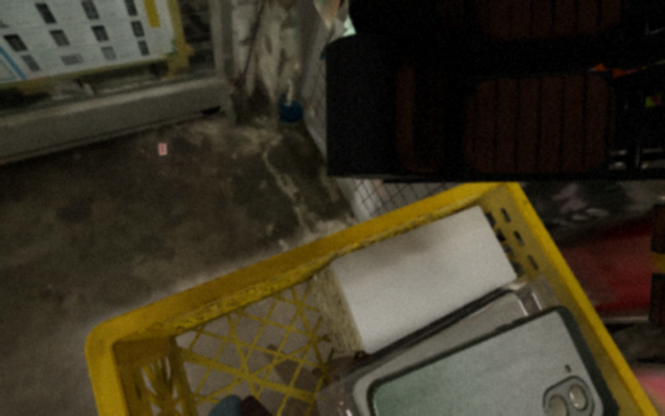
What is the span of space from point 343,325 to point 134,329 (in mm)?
157

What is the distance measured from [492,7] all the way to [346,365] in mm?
293

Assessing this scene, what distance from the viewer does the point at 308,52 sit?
102.7cm

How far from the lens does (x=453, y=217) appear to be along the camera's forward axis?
0.292 m

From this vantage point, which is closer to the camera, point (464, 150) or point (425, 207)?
point (464, 150)

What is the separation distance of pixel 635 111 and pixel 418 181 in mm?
43

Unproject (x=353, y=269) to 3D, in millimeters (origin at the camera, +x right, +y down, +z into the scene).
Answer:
(17, 49, 249)

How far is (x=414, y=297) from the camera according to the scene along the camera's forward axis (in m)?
0.255

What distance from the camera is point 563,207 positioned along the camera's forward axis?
1.055ft

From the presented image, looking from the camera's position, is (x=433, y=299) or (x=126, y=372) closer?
(x=126, y=372)

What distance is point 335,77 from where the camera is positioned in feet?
0.147

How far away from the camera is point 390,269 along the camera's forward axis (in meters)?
0.257

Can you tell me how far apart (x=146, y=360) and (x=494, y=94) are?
0.238m

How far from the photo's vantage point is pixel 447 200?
0.837 feet

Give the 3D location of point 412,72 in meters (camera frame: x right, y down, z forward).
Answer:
(0.012, -0.020, 0.045)

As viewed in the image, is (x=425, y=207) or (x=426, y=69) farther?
(x=425, y=207)

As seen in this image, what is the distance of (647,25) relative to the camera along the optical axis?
0.198ft
